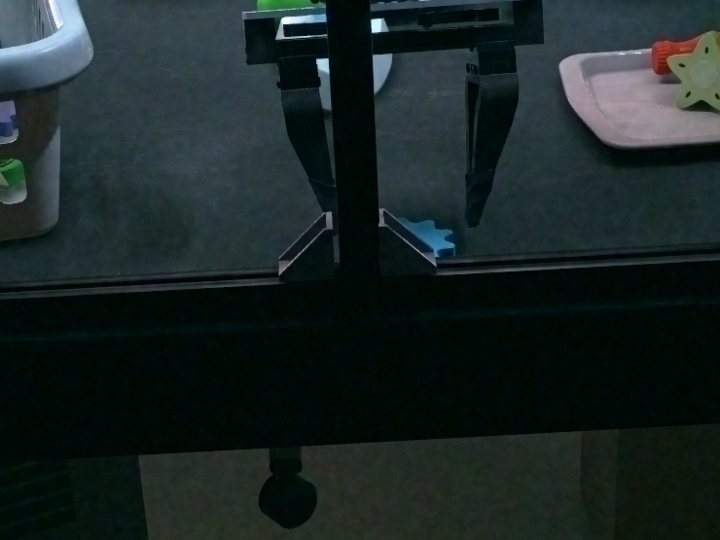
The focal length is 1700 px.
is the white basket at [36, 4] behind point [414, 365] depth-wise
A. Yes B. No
A. Yes
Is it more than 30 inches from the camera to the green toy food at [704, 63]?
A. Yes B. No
A. Yes
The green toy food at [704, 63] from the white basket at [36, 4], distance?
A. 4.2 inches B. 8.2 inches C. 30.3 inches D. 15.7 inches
D. 15.7 inches
